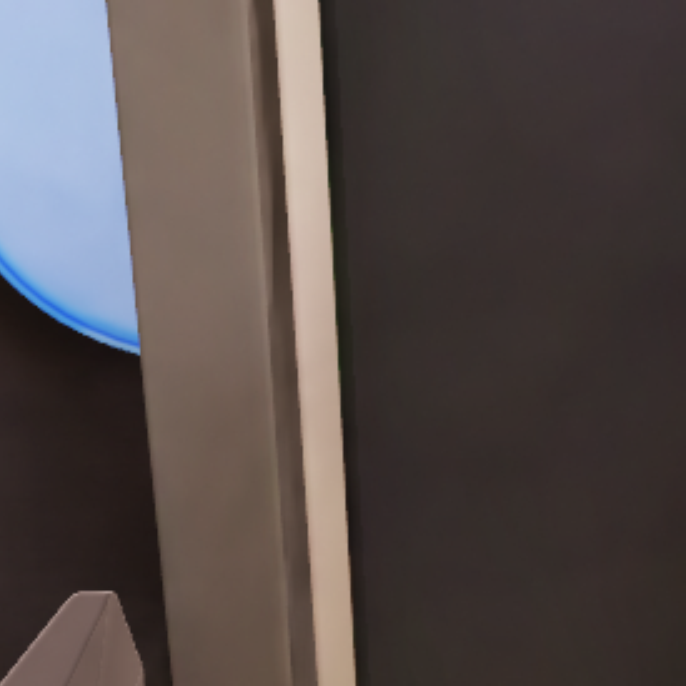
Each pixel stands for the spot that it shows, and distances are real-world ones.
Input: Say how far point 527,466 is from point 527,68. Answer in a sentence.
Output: They're about 2.8 cm apart.
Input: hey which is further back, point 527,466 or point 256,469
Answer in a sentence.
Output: Point 256,469 sits farther back.
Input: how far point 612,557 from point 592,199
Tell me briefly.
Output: Roughly 2.6 cm.
